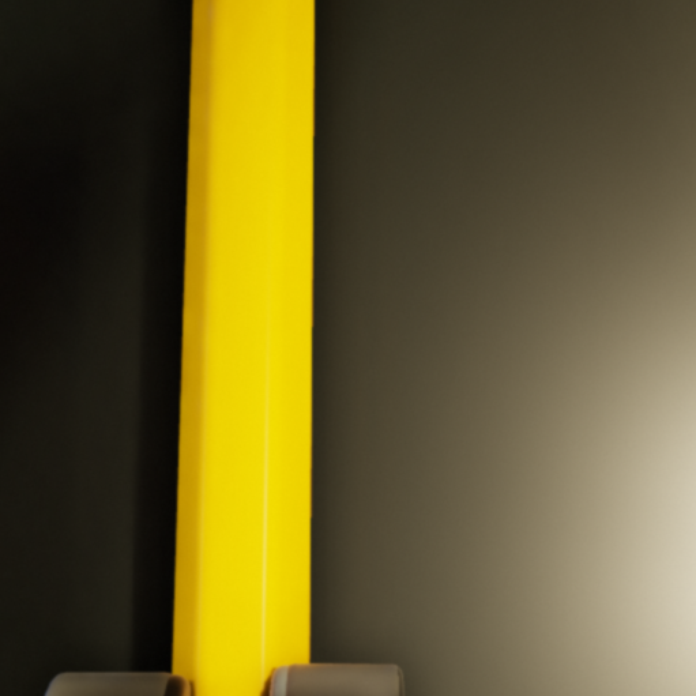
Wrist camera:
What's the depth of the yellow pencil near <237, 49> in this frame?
Around 3.4 inches.
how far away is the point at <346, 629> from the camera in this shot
Around 3.8 inches.
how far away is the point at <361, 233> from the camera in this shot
Around 4.0 inches.
